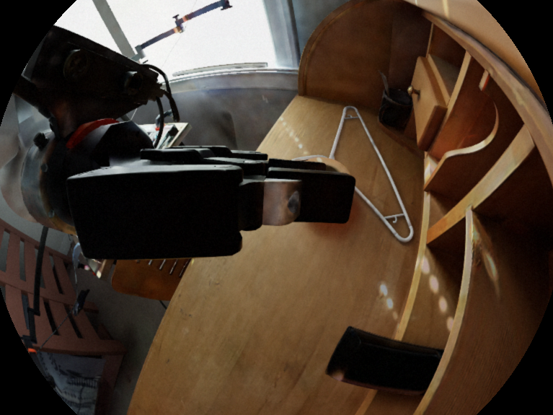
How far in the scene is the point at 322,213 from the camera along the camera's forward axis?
3.22 inches

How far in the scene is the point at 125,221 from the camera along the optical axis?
0.044 metres

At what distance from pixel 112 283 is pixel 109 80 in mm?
468

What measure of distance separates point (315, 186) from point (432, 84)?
289mm

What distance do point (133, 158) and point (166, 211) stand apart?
0.082 metres

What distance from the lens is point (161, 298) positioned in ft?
1.570

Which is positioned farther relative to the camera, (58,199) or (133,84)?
(133,84)

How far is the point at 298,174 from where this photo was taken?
76 millimetres

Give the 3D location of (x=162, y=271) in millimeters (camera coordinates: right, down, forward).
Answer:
(-323, 180, 480)

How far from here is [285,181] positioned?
6.6 cm

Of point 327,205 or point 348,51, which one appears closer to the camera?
point 327,205

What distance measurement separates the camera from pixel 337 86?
0.503 metres

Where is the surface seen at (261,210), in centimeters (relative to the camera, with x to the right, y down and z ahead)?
(-0.5, 0.1, 6.7)

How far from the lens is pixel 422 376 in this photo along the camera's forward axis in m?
0.094

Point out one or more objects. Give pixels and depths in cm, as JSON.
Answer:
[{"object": "small drawer", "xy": [427, 100], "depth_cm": 19.5}, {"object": "black bar", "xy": [412, 376], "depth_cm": 9.8}, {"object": "white hanger", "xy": [380, 157], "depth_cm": 41.0}]

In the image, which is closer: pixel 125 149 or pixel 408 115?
pixel 125 149

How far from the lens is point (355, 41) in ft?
1.154
